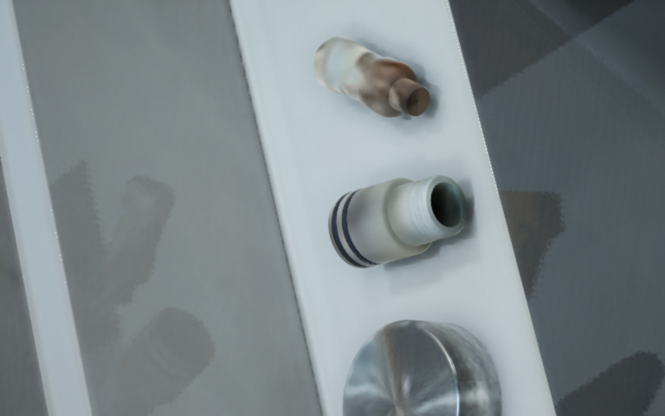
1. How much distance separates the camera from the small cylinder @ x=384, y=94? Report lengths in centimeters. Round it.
84
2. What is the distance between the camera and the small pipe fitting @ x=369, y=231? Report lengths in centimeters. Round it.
82
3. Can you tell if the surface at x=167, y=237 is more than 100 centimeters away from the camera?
Nope.
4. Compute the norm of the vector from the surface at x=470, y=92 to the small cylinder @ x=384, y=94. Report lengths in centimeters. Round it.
3
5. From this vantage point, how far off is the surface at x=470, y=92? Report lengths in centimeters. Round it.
83
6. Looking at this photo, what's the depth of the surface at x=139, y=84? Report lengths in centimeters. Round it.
88
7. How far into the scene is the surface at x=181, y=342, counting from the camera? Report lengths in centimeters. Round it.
84
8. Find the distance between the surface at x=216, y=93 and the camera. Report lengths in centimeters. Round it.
90
